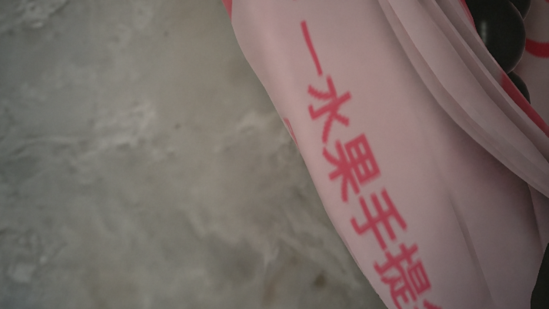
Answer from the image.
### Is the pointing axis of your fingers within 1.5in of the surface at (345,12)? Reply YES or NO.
YES

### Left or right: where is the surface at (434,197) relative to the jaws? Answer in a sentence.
Pretty sure it's right.

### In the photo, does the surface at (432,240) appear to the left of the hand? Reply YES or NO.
NO

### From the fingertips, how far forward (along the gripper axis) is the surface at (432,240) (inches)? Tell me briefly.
Around 2.0in forward.

